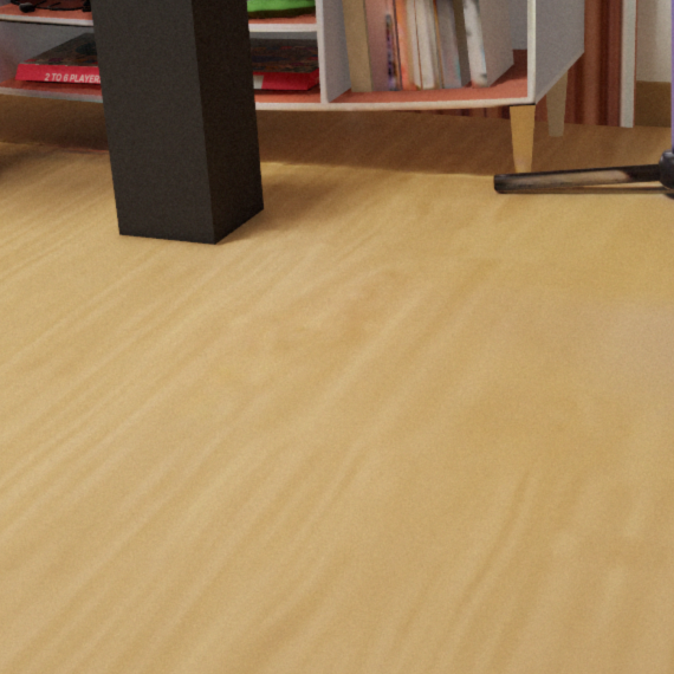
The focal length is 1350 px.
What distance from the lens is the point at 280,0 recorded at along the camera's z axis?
1.926 m

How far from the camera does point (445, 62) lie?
189.6 cm

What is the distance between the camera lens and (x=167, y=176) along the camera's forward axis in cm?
171.1

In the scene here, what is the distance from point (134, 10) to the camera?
5.351 ft

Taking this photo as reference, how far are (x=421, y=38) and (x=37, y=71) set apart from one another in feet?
2.062

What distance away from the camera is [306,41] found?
218.5 centimetres

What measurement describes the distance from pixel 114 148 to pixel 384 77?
0.431m

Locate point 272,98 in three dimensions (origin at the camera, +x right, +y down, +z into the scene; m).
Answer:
(-0.094, -0.349, 1.974)

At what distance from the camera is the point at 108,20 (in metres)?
1.652

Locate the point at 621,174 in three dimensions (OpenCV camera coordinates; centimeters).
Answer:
(38.6, -22.0, 180.7)

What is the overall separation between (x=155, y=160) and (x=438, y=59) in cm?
45.1

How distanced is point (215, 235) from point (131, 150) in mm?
150

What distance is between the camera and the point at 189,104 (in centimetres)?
165.4

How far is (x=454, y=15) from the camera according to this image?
6.114ft

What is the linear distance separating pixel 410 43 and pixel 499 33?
137 mm

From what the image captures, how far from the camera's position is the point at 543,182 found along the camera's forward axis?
6.007 feet

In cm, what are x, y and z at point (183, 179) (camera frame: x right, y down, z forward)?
(-19.2, -19.8, 170.2)

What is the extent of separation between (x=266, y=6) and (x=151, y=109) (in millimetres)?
338
